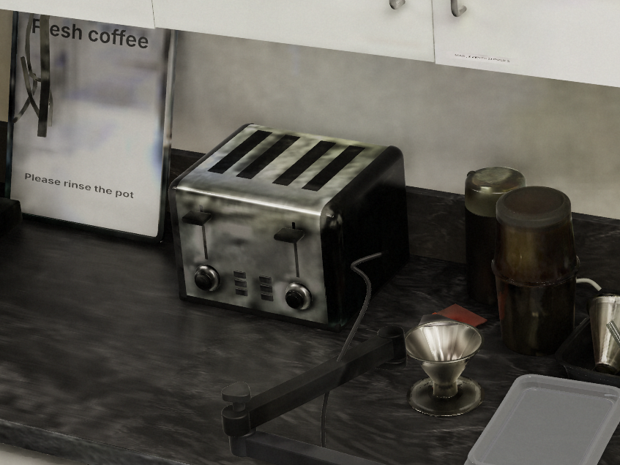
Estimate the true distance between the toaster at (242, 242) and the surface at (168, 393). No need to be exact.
Estimated: 25 cm.
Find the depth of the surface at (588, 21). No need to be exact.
243 cm or so.
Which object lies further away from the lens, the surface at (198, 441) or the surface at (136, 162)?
The surface at (136, 162) is the farther one.
